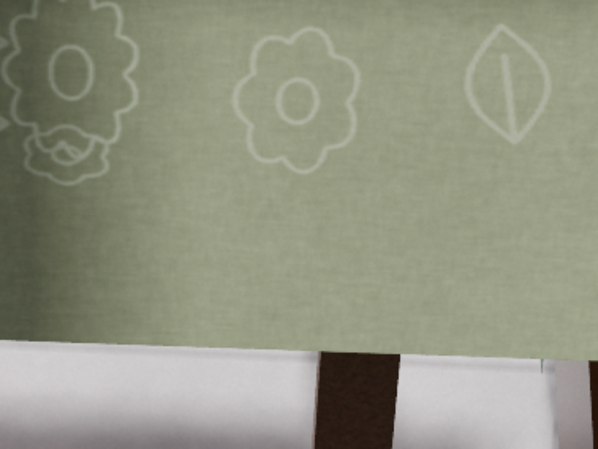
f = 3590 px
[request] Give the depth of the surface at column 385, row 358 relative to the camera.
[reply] Approximately 1.80 m.
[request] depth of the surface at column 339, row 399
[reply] Roughly 1.82 m from the viewpoint.
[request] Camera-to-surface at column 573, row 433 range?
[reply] Around 2.23 m.
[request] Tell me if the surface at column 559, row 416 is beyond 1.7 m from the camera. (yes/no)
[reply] Yes
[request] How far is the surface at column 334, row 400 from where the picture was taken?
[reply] The surface at column 334, row 400 sits about 1.82 m away.
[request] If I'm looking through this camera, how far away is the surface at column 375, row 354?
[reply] 1.79 m or so.
